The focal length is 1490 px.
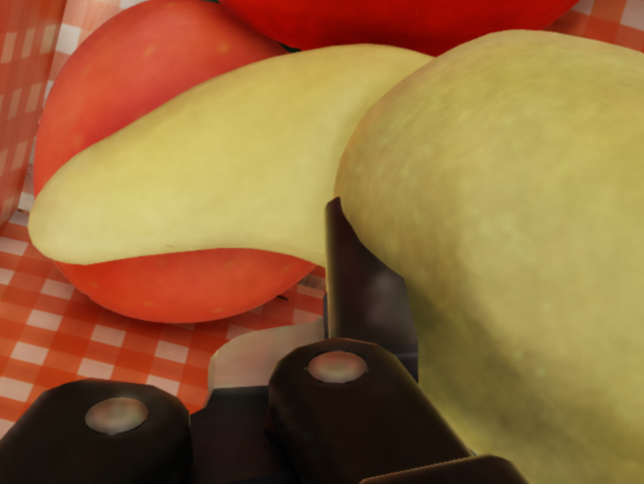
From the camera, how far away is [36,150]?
23.2 cm

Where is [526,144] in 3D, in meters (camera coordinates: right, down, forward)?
(0.019, -0.009, 0.137)

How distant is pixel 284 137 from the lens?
19.6cm

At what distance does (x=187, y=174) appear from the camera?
0.196 m

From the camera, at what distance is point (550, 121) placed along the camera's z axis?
13.8 cm

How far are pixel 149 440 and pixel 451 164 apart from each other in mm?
42

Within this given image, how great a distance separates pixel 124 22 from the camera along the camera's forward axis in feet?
0.759

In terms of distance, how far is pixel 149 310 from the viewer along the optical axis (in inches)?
9.13

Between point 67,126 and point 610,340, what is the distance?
11.9cm

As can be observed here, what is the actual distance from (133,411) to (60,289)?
0.441 ft

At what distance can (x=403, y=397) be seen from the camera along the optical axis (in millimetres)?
120

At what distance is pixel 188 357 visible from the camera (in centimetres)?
24.3

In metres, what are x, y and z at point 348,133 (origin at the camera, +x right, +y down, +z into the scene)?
(0.003, -0.014, 0.198)

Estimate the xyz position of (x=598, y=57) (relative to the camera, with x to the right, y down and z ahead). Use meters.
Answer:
(0.027, -0.018, 0.149)

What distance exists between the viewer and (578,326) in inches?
5.10
